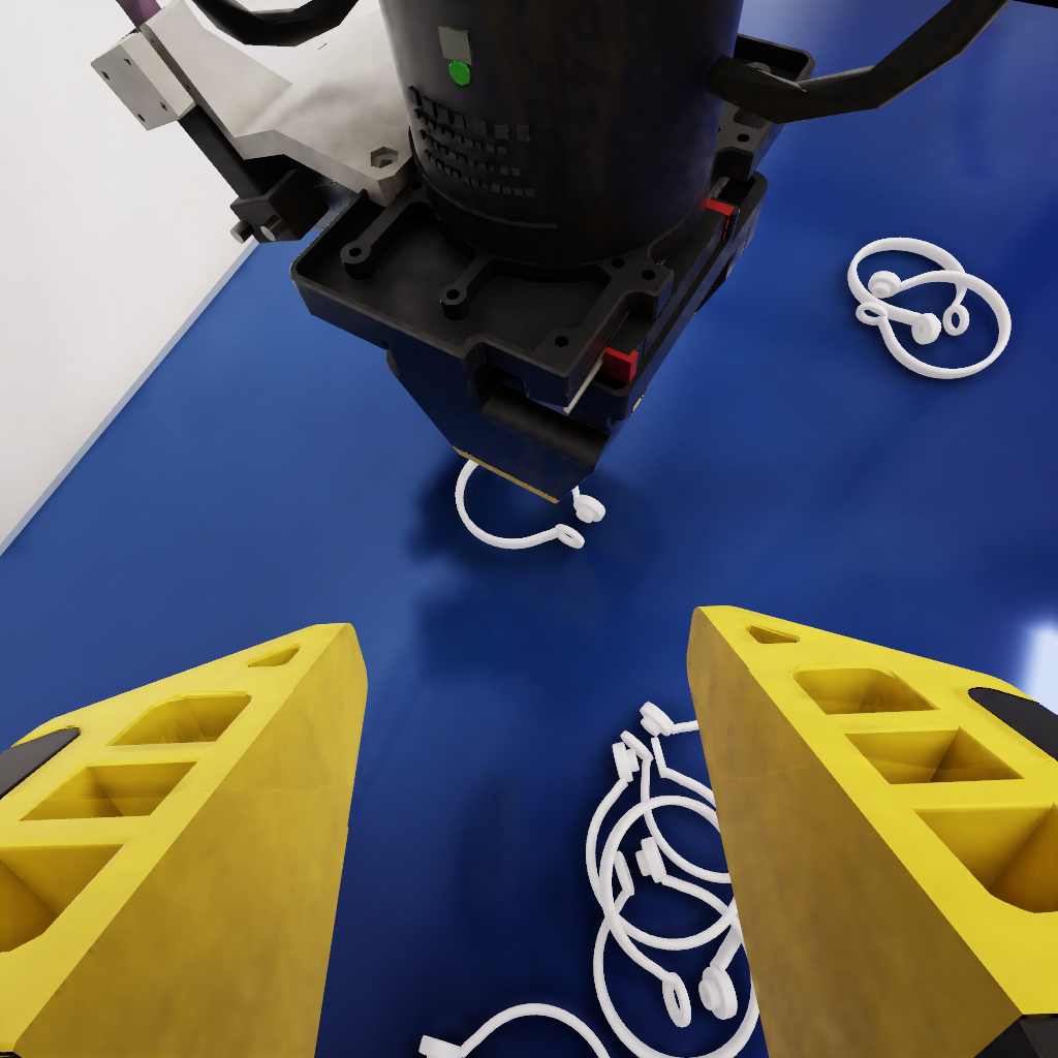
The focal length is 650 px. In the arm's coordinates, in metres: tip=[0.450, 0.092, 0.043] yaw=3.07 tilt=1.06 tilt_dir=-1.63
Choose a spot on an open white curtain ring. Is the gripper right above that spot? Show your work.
Open white curtain ring: at (612, 847)
Going straight down, the gripper lands at: (549, 736)
Offset right in the picture ≈ 0.015 m
Offset up in the picture ≈ -0.032 m
Picture right, in the arm's axes = (cos(yaw), sin(yaw)) = (cos(3.07), sin(3.07)) = (-0.997, 0.072)
Picture up, in the arm's axes = (-sin(yaw), cos(yaw)) = (-0.072, -0.997)
Move = offset right * picture right + offset up * picture up = 0.015 * (-0.997, 0.072) + (-0.032) * (-0.072, -0.997) = (-0.013, 0.033) m
Target = tip + move = (0.450, 0.092) + (-0.013, 0.033) = (0.437, 0.125) m
Distance to move = sqrt((-0.013)^2 + 0.033^2) = 0.035 m
Lined up (within 0.02 m)? 0.035 >= 0.02, so no
